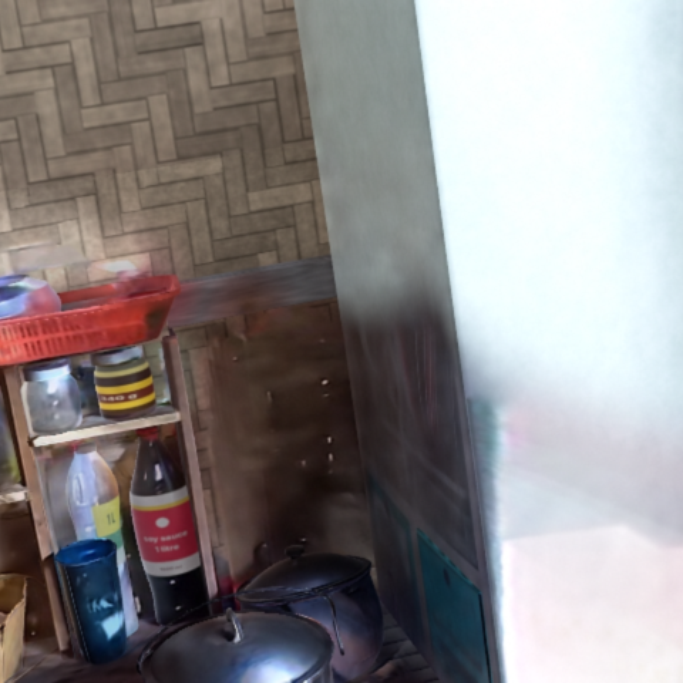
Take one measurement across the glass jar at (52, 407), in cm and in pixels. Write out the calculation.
Actual span ≈ 7.1 cm
Edges: (47, 380), (58, 435)
Span in pixels = √((58 - 47)² + (435 - 380)²) = 56 px
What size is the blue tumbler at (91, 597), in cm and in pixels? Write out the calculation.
Actual span ≈ 16.0 cm
Edges: (84, 539), (99, 664)
Span in pixels = √((99 - 84)² + (664 - 539)²) = 126 px
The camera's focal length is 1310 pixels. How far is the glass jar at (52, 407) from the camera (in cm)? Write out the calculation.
Depth = focal length × actual span / span in pixels = 1310 × 7.1 / 56 = 166.1 cm
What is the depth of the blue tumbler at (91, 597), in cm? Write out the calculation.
Depth = focal length × actual span / span in pixels = 1310 × 16.0 / 126 = 166.3 cm
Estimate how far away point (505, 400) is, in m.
1.267
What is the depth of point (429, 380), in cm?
136.4
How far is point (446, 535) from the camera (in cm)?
141.1
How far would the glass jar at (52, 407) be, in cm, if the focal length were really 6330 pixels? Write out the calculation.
Depth = focal length × actual span / span in pixels = 6330 × 7.1 / 56 = 802.6 cm
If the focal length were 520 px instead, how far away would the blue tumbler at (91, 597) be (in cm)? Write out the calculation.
Depth = focal length × actual span / span in pixels = 520 × 16.0 / 126 = 66.0 cm
